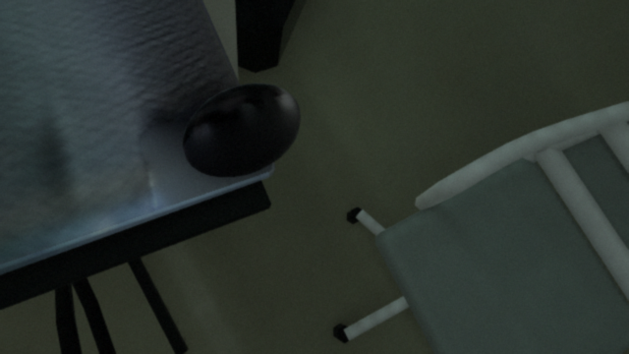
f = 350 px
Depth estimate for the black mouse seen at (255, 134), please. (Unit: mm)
Along the camera's viewing axis, the black mouse seen at (255, 134) is 252 mm out.
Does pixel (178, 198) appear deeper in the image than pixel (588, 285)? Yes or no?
no
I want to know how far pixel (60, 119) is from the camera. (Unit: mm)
The z-distance from the camera to pixel (60, 119) is 256 mm.
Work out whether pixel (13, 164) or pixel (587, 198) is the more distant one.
Of pixel (13, 164) and pixel (587, 198), the more distant from the viewpoint is pixel (587, 198).
